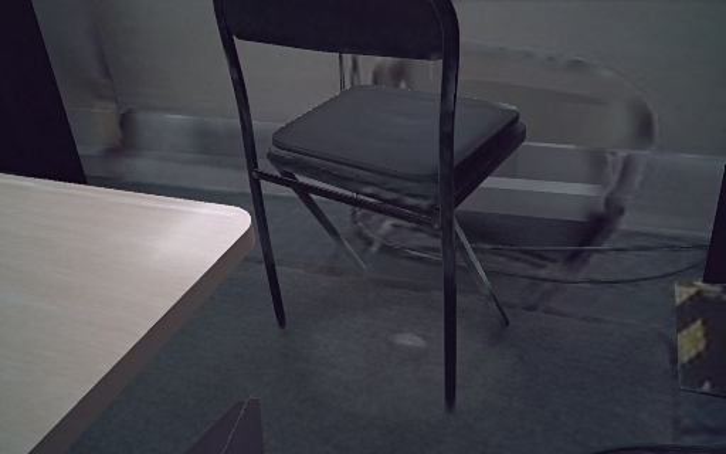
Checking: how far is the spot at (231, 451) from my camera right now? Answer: 5.4 centimeters.
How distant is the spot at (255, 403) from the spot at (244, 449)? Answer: 1.0 centimeters.
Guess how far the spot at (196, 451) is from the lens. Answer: 5.4 centimeters.
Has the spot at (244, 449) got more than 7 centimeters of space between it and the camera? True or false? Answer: False.
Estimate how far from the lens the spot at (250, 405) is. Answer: 6.4 centimeters.
